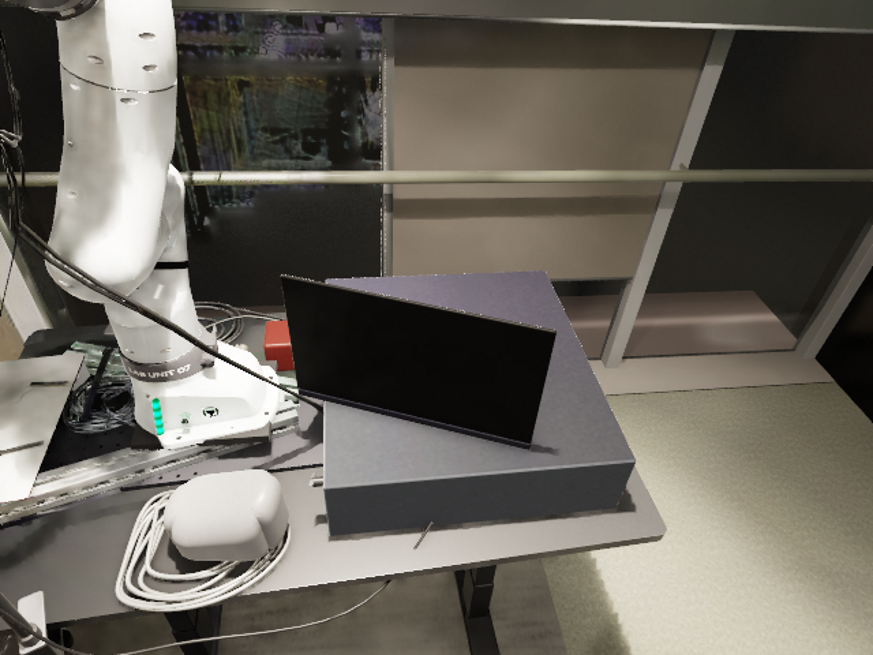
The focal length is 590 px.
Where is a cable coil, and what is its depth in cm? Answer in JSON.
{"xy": [209, 303], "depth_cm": 122.6}
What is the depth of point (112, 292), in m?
0.635
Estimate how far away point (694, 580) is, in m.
1.782
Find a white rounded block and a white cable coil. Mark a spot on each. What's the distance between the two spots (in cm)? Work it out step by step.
White rounded block: at (217, 531), depth ~ 74.9 cm
White cable coil: at (266, 562), depth ~ 80.9 cm
Difference in the image plane ~ 7.8 cm
Depth difference = 80.9 - 74.9 = 6.0 cm
Straight-line distance = sqrt(difference in the image plane**2 + depth difference**2) = sqrt(7.8**2 + 6.0**2) = 9.8 cm
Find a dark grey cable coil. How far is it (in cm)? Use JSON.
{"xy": [127, 418], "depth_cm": 97.4}
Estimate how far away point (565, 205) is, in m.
1.983
